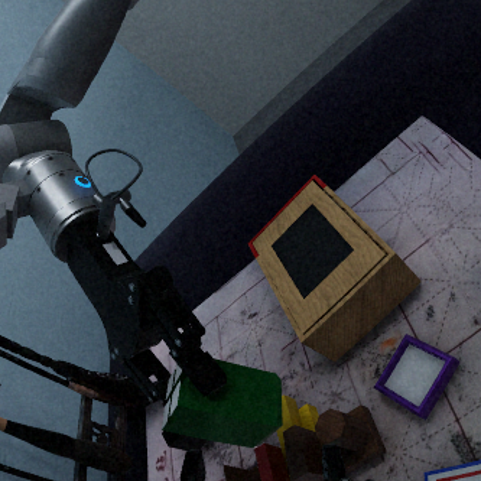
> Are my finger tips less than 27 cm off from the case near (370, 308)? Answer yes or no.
Yes
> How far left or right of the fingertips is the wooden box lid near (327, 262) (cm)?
Right: 5.8 cm
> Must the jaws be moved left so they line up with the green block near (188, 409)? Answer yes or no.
Yes
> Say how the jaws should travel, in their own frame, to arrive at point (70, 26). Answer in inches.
Left: 6.4 in, up: 10.0 in, forward: 7.4 in
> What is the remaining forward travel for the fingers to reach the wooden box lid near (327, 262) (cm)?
About 19.2 cm
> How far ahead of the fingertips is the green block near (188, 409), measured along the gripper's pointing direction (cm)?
About 3.7 cm
